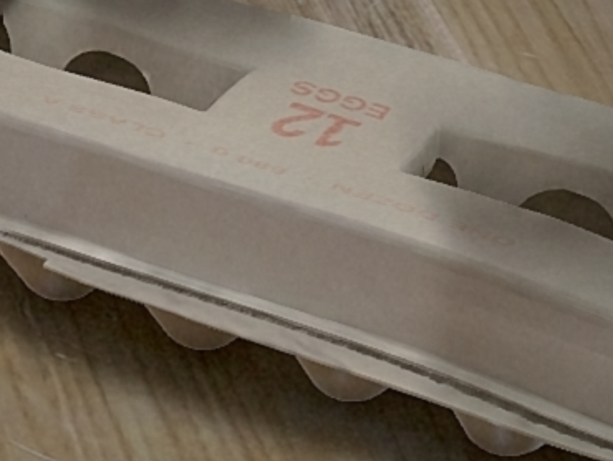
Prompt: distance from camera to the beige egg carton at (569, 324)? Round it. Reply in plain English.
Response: Maybe 26 in.

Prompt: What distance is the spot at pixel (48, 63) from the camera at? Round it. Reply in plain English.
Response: I'd estimate 30 in.

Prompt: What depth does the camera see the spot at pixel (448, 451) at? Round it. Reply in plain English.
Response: Maybe 28 in.

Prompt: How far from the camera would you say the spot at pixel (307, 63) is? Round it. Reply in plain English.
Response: Maybe 29 in.

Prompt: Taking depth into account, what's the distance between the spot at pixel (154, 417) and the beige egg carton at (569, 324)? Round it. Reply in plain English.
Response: approx 5 in

